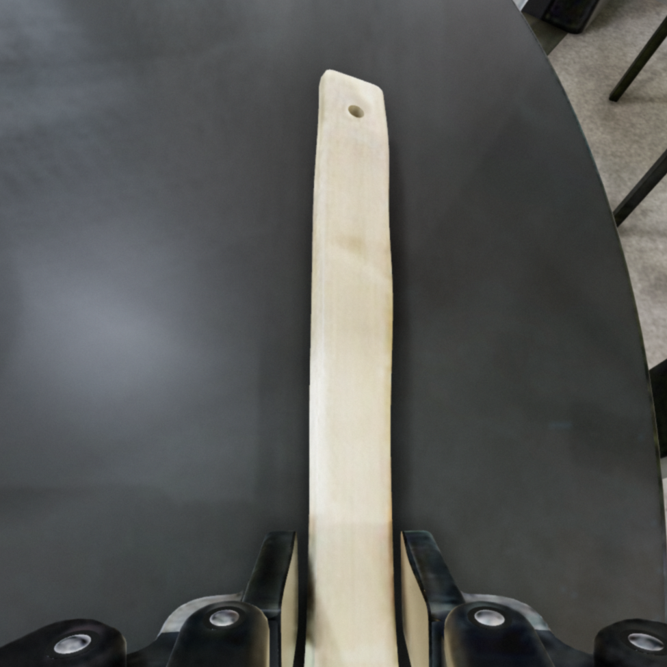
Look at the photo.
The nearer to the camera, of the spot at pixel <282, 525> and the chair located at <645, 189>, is the spot at pixel <282, 525>.
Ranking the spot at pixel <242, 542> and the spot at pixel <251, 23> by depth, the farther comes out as the spot at pixel <251, 23>.
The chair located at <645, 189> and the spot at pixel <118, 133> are 1124 mm apart.
